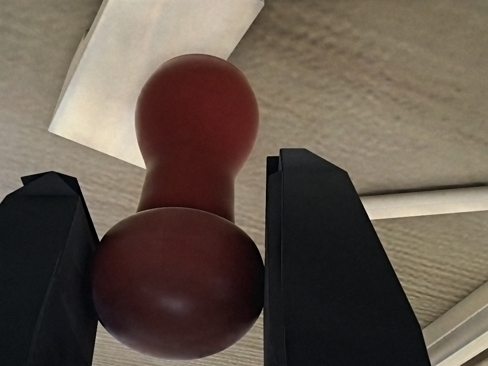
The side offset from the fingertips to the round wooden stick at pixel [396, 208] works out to 6.5 centimeters to the right.
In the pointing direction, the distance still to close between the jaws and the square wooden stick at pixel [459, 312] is 7.9 centimeters.
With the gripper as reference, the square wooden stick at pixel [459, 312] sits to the right.
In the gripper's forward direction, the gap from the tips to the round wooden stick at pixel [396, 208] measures 7.5 centimeters.
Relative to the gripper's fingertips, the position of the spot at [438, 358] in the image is lower.
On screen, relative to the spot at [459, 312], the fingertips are higher.
